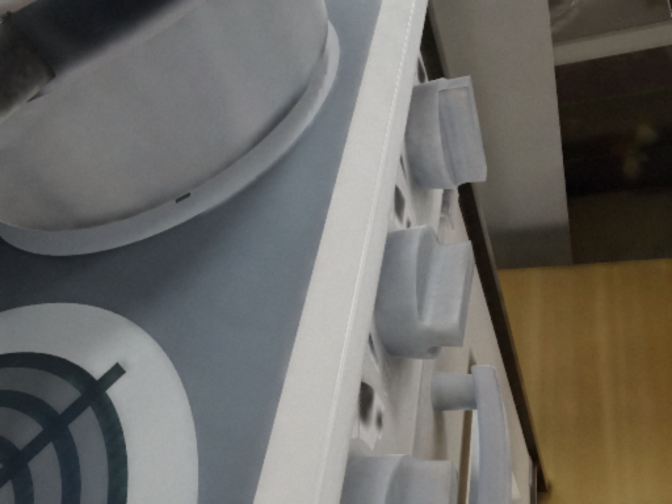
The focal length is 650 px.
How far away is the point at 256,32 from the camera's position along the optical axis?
0.148m

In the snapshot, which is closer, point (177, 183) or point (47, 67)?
point (47, 67)

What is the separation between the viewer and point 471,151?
235mm

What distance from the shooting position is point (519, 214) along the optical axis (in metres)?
0.831

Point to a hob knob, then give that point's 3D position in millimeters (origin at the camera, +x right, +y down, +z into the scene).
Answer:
[440, 151], at (35, -34, 221)

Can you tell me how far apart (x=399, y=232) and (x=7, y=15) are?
11.2 centimetres

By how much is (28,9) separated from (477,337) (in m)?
0.271

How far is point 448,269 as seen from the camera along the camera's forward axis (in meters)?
0.194

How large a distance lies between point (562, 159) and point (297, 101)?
0.650 metres

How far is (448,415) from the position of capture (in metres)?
0.269

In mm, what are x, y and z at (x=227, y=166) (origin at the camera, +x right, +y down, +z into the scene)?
(-27, -21, 161)

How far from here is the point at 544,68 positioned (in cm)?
67.0

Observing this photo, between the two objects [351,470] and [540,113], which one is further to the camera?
[540,113]

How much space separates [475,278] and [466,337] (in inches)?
1.71

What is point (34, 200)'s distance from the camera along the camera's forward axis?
154 millimetres

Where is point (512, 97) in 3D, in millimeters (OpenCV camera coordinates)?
(190, -166, 702)

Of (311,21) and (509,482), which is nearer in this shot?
(311,21)

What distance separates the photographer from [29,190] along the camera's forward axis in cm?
15.1
